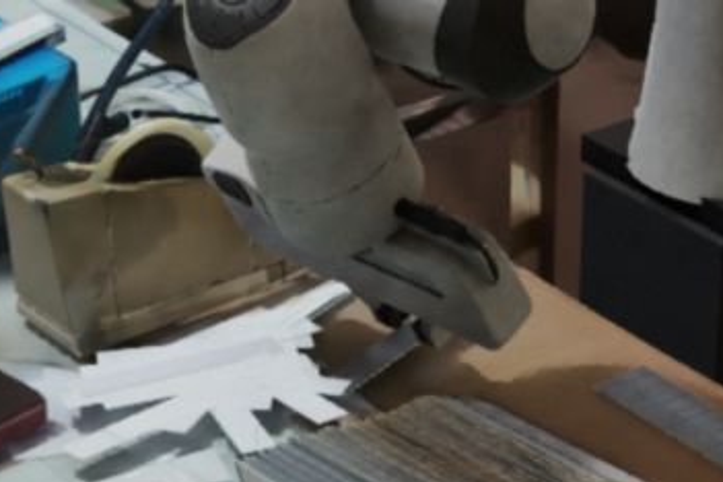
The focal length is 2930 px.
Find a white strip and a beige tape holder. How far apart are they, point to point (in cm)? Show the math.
White strip: at (361, 369), depth ≈ 171.1 cm
Beige tape holder: at (128, 244), depth ≈ 174.2 cm
Gap across the image ≈ 15.9 cm
Depth gap = 174.2 - 171.1 = 3.1 cm
Distance = sqrt(gap across the image^2 + depth gap^2) = sqrt(15.9^2 + 3.1^2) = 16.2 cm
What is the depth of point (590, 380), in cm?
172.4
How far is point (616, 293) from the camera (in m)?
1.997
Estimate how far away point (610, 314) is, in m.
2.010
